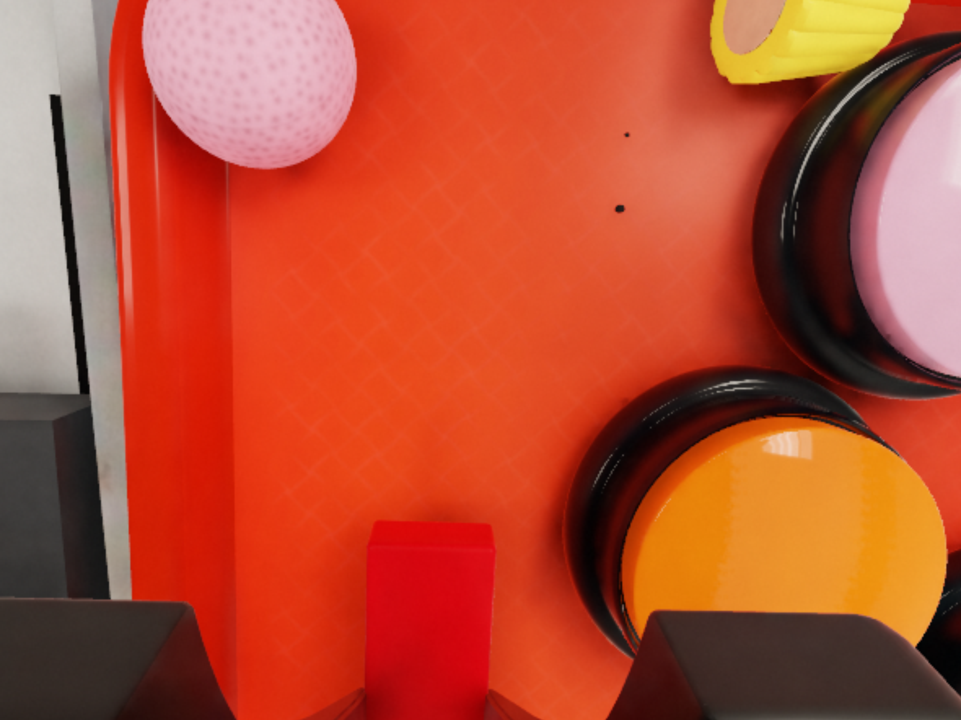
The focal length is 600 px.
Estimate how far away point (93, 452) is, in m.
0.16
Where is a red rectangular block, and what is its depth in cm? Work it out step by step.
Position in the image: (409, 675)
Endpoints: (365, 625), (491, 629)
Apparent size = sqrt((491 - 365)^2 + (629 - 625)^2) = 126 px
Real size: about 2.8 cm
Depth = focal length * real size / apparent size = 600 * 2.8 / 126 = 13.3 cm
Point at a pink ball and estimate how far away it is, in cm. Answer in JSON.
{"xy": [227, 2], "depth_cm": 10.1}
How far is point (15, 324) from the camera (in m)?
0.17
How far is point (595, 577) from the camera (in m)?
0.15
